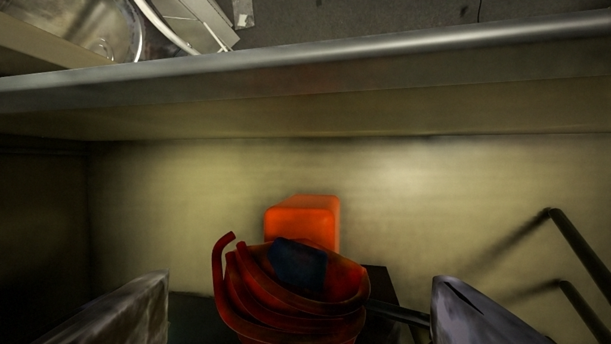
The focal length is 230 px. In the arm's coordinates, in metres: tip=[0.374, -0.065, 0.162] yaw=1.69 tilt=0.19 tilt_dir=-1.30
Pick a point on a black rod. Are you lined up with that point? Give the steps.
Black rod: at (604, 283)
Going straight down, the gripper lands at: (323, 229)
Error right in the picture ≈ 0.176 m
Error up in the picture ≈ -0.027 m
Picture right, in the arm's axes = (cos(yaw), sin(yaw)) = (cos(1.69), sin(1.69)) = (-0.119, 0.993)
Picture up, in the arm's axes = (-sin(yaw), cos(yaw)) = (-0.993, -0.119)
Move = error right * picture right + error up * picture up = 0.176 * (-0.119, 0.993) + (-0.027) * (-0.993, -0.119) = (0.006, 0.178) m
Target = tip + move = (0.374, -0.065) + (0.006, 0.178) = (0.380, 0.113) m
Distance to move = sqrt(0.006^2 + 0.178^2) = 0.178 m
Lined up (within 0.02 m)? 0.178 >= 0.02, so no
